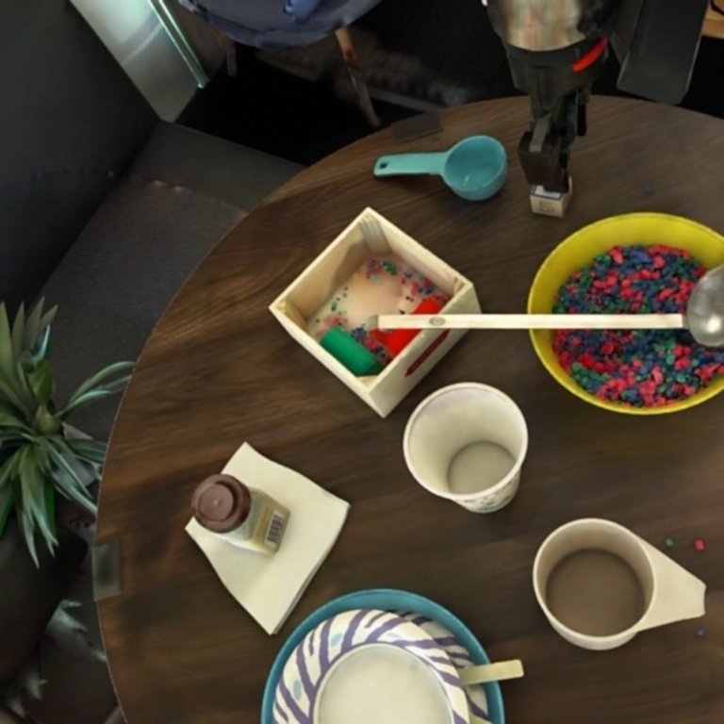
1. What distance separates the potted plant at (33,433) from the pitcher at (578,568)? Measure in metres. Answer in a sentence.
It comes to 1.039 m.
2. camera to the teal scoop at (485,166) longer than camera to the pitcher at (578,568)?
yes
3. Work out how far the patterned paper cup at (451,435) is from the camera's viewpoint. Measure in metres. Answer in a sentence.
It's 0.675 m away.
